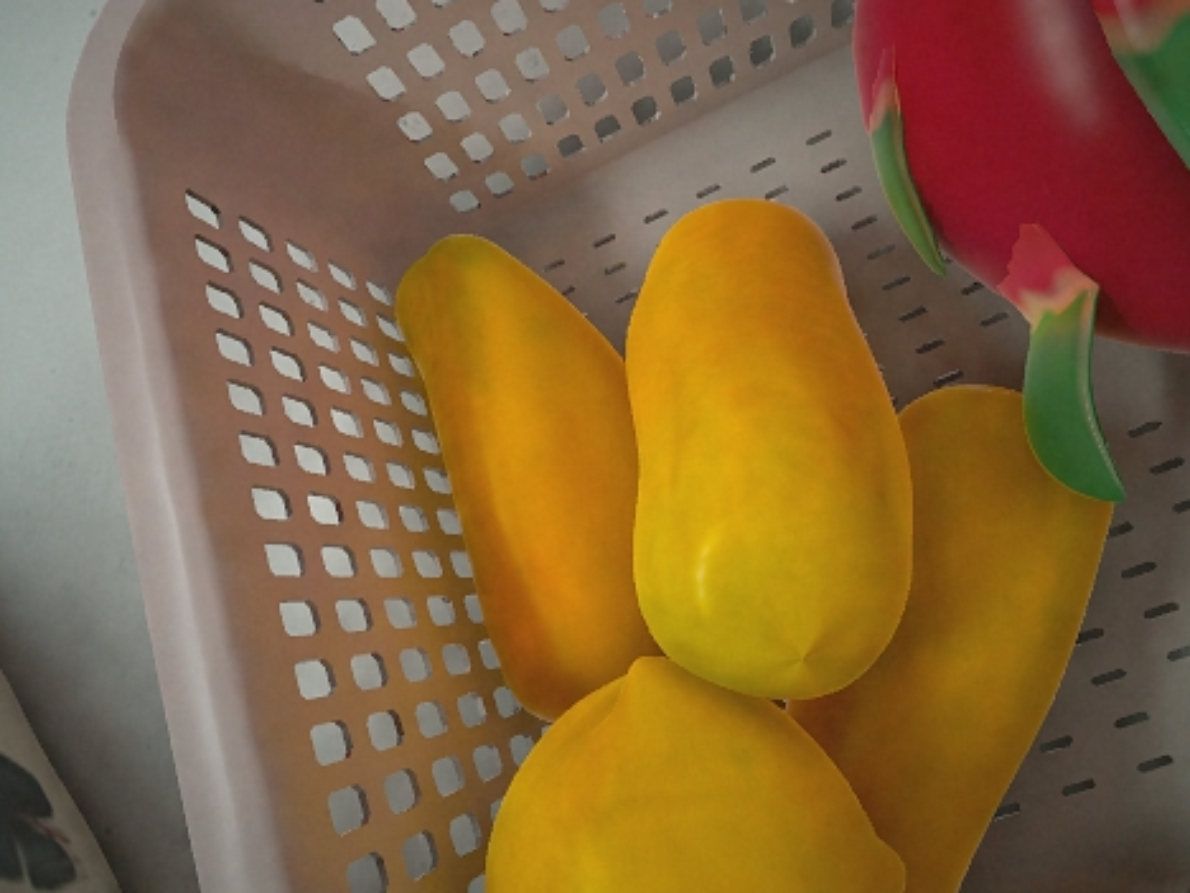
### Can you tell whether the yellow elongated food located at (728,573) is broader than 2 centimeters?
yes

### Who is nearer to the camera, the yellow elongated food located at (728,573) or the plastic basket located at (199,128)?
the yellow elongated food

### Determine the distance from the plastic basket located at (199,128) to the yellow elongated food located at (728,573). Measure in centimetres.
approximately 14.0 centimeters

